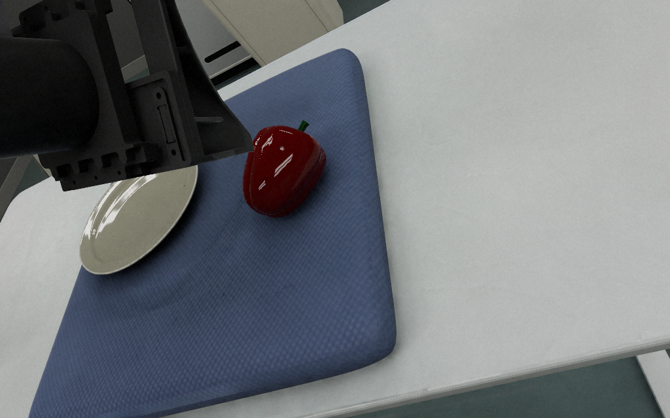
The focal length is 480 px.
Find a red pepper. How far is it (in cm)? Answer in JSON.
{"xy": [281, 174], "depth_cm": 45.0}
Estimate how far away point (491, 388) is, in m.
1.049
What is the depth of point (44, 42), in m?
0.237
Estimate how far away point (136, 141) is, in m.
0.252
